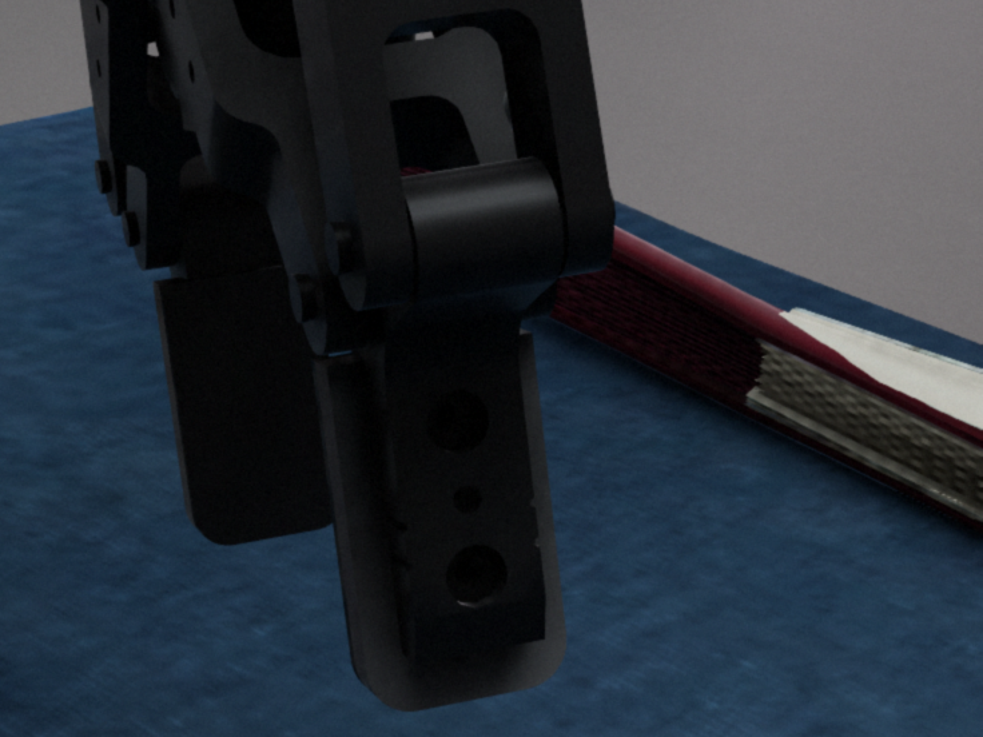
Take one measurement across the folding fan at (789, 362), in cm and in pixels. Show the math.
Actual span ~ 3.1 cm
Edge pixels: (760, 424), (814, 313)
Span in pixels = sqrt((814 - 760)**2 + (424 - 313)**2) = 123 px
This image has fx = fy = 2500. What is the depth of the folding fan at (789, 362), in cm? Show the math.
Depth = focal length * actual span / span in pixels = 2500 * 3.1 / 123 = 63.0 cm
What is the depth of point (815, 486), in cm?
60.0
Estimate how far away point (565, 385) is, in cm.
64.7
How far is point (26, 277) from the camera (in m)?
0.699
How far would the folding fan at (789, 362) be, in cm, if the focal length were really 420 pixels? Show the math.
Depth = focal length * actual span / span in pixels = 420 * 3.1 / 123 = 10.6 cm
